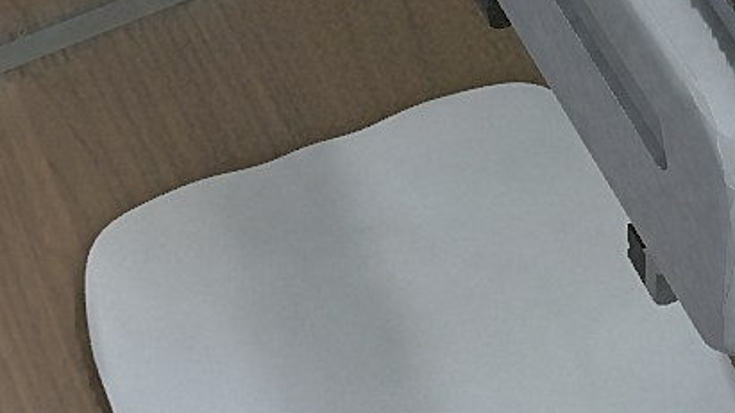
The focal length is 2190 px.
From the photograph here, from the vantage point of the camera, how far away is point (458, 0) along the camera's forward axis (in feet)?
2.995

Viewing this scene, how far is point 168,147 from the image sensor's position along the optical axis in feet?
2.897

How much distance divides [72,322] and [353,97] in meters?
0.148

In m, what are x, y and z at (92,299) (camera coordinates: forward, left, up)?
(0.814, 0.103, -0.035)

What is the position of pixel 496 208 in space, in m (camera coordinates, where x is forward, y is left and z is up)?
(0.841, -0.049, -0.001)

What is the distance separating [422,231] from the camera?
33.13 inches

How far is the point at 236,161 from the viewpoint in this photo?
87.6 centimetres

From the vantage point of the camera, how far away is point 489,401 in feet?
2.628

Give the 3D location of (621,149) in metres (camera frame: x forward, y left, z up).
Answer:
(0.457, -0.052, 0.012)

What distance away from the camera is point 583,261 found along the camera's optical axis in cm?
82.5

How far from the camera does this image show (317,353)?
817 millimetres

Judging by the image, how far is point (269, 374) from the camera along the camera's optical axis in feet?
2.667

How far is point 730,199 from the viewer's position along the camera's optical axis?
0.409 metres
